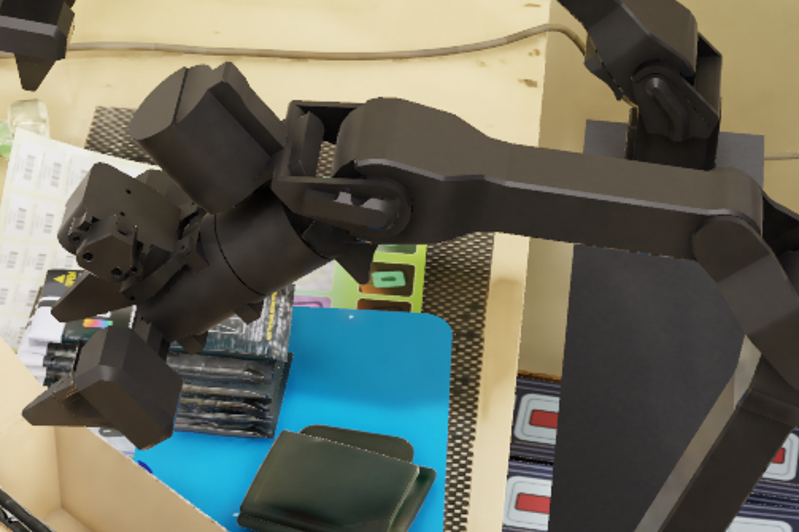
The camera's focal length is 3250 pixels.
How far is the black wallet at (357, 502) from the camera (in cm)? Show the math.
Physical span ≈ 11.0 cm
Opposite edges: (255, 475), (414, 517)
Span in pixels = sqrt((414 - 255)^2 + (517 - 475)^2) = 164 px
Distance = focal length * physical span / span in pixels = 3250 * 11.0 / 164 = 218.0 cm
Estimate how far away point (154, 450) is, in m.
2.230
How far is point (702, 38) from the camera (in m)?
2.456
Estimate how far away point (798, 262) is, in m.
1.782
